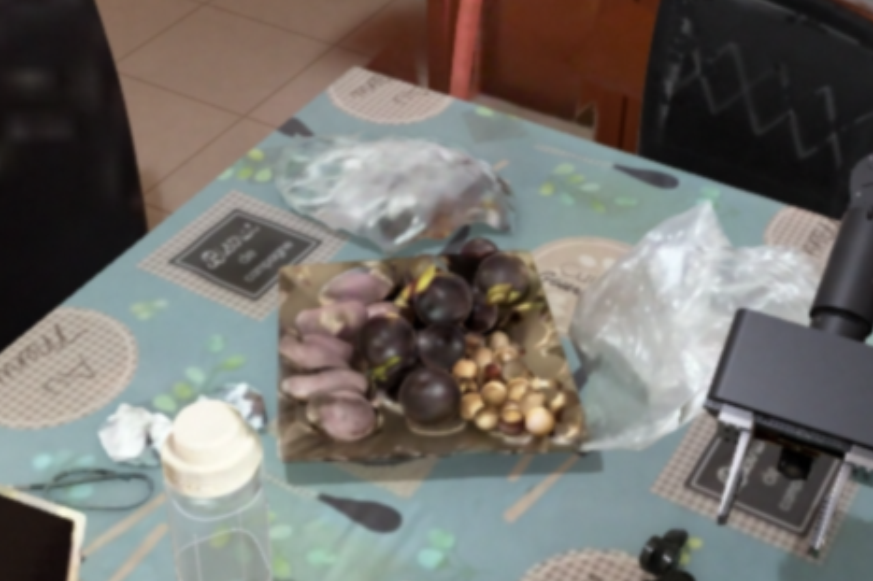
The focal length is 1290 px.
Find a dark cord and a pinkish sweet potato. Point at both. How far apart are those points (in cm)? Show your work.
Dark cord: pixel (116, 475), depth ≈ 118.0 cm
Pinkish sweet potato: pixel (365, 281), depth ≈ 131.5 cm
Difference in the image plane ≈ 28.1 cm
Depth difference = 131.5 - 118.0 = 13.5 cm
Total distance = sqrt(difference in the image plane^2 + depth difference^2) = sqrt(28.1^2 + 13.5^2) = 31.2 cm
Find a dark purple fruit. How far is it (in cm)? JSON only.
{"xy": [492, 279], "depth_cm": 132.2}
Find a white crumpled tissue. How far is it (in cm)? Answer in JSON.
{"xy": [116, 436], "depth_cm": 119.7}
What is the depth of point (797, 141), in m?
1.665
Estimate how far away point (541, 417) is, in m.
1.204
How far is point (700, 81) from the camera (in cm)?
173.6
